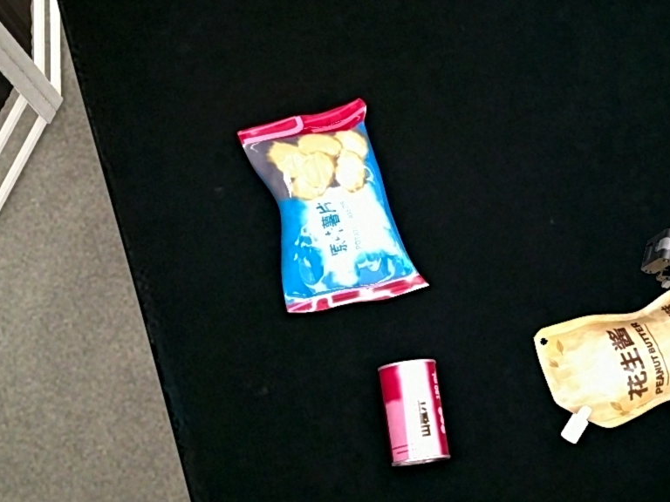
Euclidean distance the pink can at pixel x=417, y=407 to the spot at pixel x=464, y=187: 0.23 meters
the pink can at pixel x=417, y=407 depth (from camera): 1.18 meters
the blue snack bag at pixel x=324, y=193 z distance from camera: 1.25 meters
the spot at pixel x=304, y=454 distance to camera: 1.23 meters
